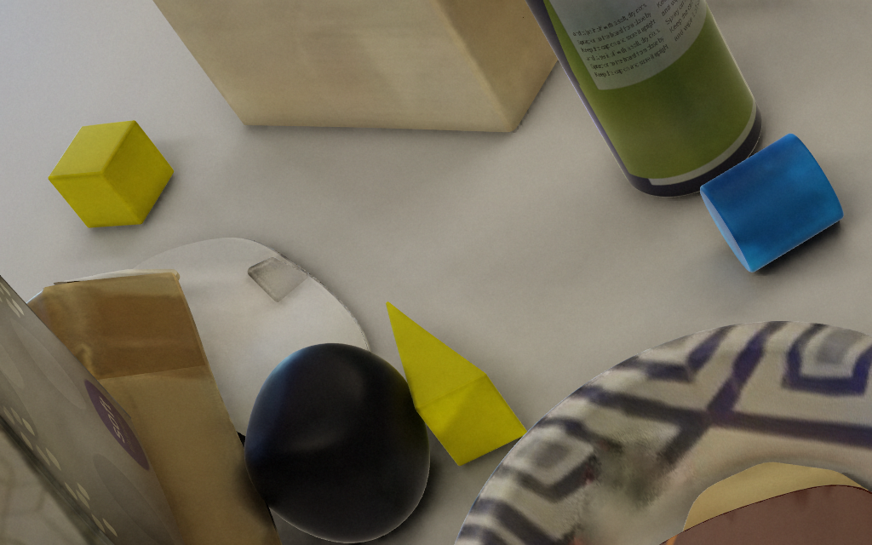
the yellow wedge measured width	0.8 inches
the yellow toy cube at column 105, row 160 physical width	1.7 inches
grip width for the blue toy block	1.5 inches
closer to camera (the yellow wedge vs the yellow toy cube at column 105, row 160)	the yellow wedge
